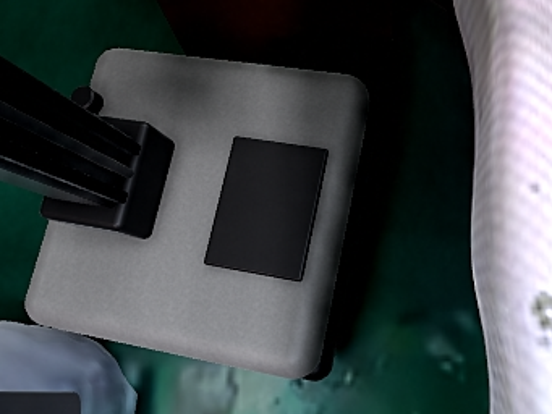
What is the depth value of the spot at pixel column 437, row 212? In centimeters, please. approx. 86.6 cm
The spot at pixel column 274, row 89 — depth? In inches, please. approx. 31.3 in
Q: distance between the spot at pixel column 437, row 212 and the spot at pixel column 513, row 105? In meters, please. approx. 0.705 m
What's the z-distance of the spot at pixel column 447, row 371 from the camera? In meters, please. approx. 0.805 m
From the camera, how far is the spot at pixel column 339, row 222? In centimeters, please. approx. 73.9 cm
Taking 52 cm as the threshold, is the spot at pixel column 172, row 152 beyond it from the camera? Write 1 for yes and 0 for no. 1
